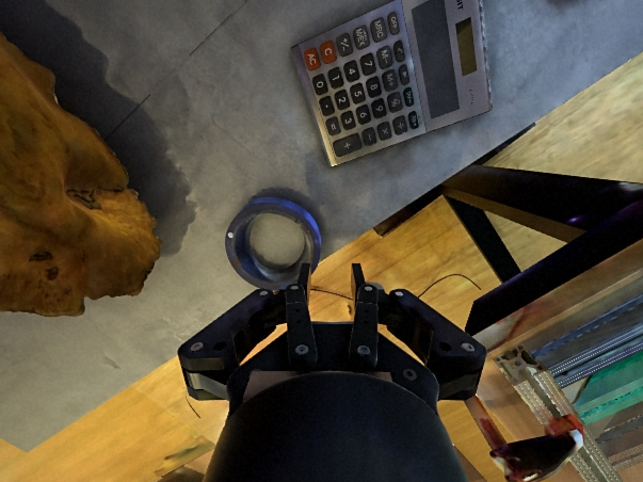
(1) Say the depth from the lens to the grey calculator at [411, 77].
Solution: 0.203 metres
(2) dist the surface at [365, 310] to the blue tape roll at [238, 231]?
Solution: 0.163 metres
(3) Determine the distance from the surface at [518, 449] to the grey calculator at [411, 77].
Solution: 0.401 metres
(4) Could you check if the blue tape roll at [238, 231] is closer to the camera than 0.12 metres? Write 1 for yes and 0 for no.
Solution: 0
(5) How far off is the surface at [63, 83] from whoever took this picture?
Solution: 0.226 metres
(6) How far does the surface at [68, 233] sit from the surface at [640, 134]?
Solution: 1.637 metres
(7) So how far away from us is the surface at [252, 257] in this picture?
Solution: 0.276 metres
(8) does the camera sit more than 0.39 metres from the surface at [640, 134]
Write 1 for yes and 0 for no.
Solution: 1
